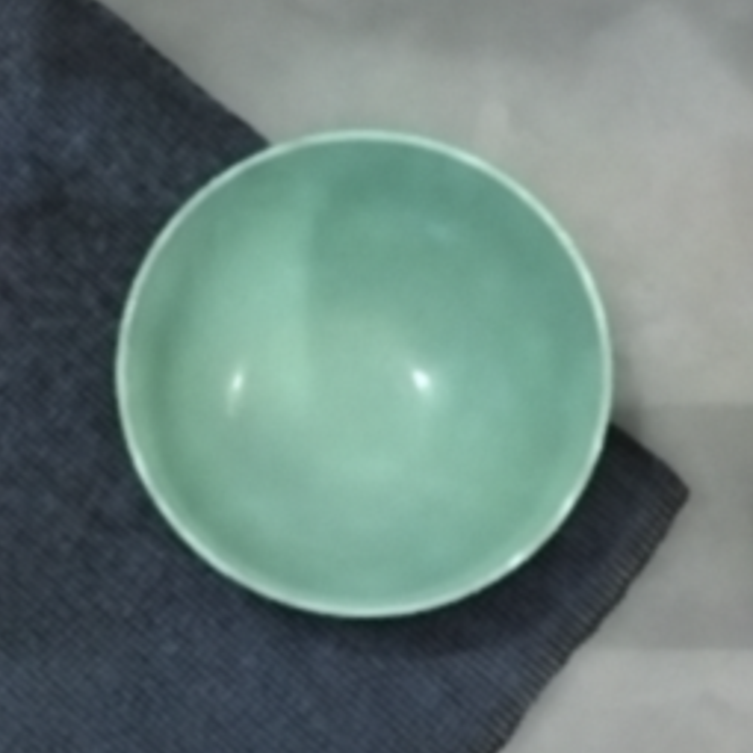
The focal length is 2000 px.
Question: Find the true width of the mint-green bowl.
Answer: 0.151 meters.

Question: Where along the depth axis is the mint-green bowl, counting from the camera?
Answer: 0.673 meters.

